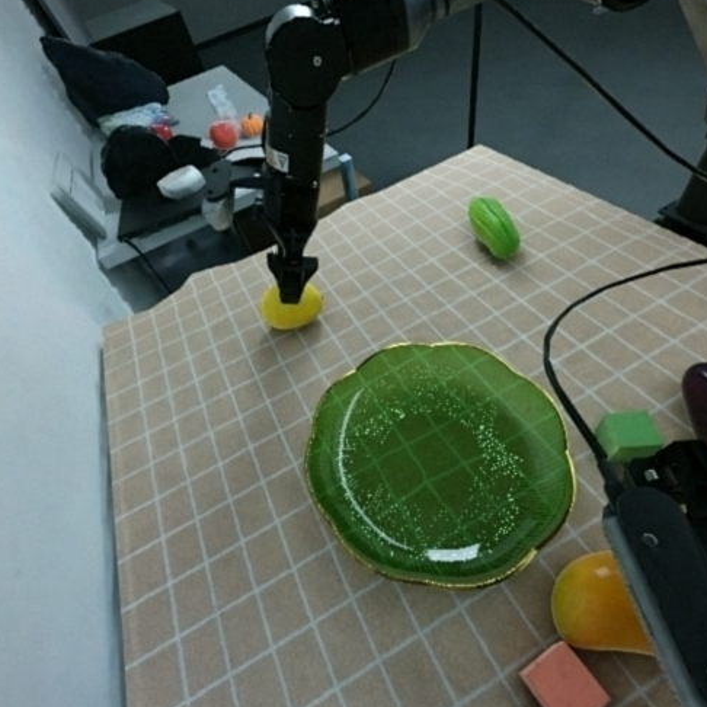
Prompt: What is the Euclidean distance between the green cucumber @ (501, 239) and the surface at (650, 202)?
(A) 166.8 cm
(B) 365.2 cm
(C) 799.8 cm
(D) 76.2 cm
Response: (A) 166.8 cm

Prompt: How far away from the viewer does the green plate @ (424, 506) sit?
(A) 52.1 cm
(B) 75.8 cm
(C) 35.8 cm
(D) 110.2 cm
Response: (C) 35.8 cm

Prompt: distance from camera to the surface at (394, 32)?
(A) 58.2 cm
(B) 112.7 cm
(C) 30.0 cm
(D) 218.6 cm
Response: (C) 30.0 cm

